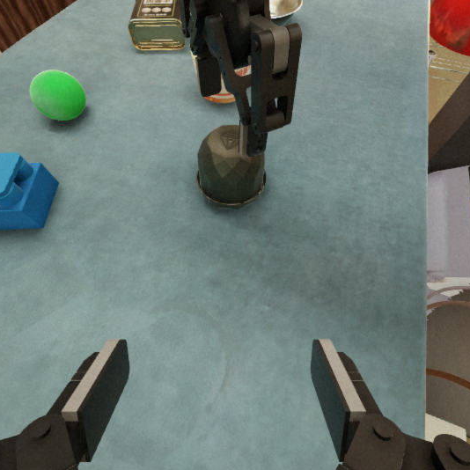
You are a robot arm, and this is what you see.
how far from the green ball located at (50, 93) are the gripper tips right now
0.380 meters.

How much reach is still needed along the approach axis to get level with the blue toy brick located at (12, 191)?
0.153 meters.

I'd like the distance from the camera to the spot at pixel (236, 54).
0.174 meters.

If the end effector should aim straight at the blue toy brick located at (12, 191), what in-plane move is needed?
Left by 0.210 meters / up by 0.051 meters.

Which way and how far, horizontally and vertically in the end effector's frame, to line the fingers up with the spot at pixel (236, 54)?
Right by 0.008 meters / up by 0.151 meters.

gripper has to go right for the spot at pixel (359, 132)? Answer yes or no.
Yes.

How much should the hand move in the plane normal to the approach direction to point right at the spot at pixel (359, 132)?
Right by 0.182 meters / up by 0.113 meters.

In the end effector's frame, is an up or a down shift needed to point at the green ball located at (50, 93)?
Up.

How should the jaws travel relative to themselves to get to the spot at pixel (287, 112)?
Right by 0.041 meters / up by 0.115 meters / forward by 0.075 meters.

